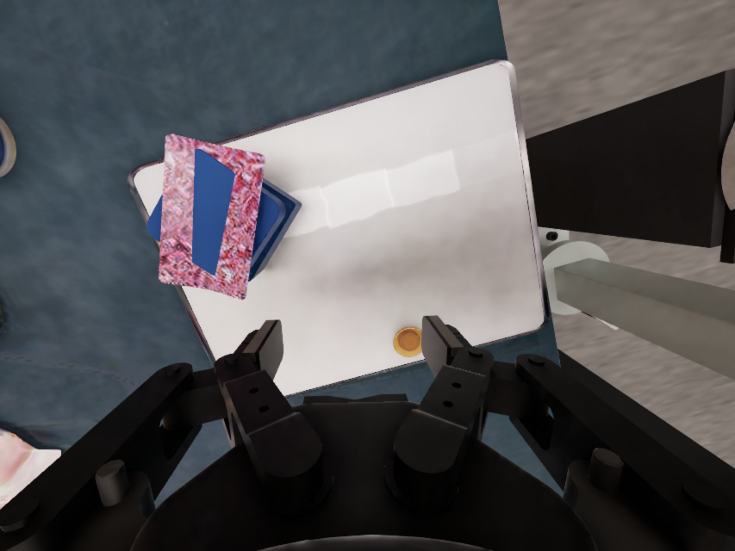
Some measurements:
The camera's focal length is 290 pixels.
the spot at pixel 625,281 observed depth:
52.6 cm.
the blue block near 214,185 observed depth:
16.1 cm.
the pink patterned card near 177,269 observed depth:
17.0 cm.
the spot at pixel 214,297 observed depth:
23.7 cm.
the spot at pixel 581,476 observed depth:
7.0 cm.
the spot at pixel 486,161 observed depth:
23.1 cm.
